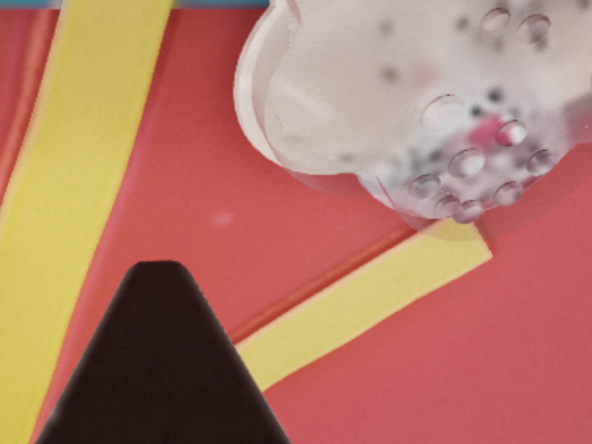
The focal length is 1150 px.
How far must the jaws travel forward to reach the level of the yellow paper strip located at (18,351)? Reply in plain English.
The fingertips would come level with the yellow paper strip located at (18,351) after a forward move of 0.094 m.
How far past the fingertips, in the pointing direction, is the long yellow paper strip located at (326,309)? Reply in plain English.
The forward distance from the fingertips along the approach axis to the long yellow paper strip located at (326,309) is 0.108 m.
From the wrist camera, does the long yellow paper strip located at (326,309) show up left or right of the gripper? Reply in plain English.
With the gripper as reference, the long yellow paper strip located at (326,309) sits to the right.
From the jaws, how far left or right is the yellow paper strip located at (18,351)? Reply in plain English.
Laterally, the yellow paper strip located at (18,351) lies away from the gripper tips by 0.027 m left.
